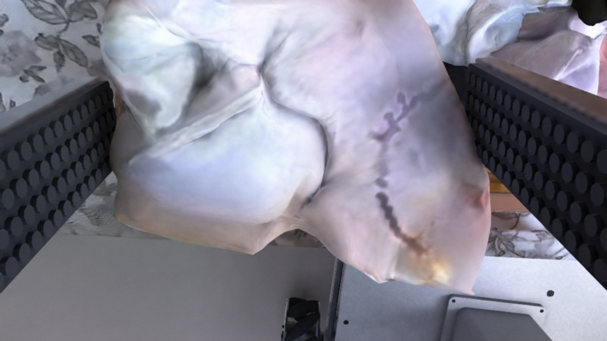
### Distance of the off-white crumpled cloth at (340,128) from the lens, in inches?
Around 4.0 in.

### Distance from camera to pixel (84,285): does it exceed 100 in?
No.

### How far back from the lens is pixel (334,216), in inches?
Around 4.2 in.

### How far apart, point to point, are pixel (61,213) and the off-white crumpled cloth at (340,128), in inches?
Around 2.2 in.

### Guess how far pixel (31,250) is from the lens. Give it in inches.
Around 3.2 in.

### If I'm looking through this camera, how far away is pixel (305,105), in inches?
Around 3.7 in.

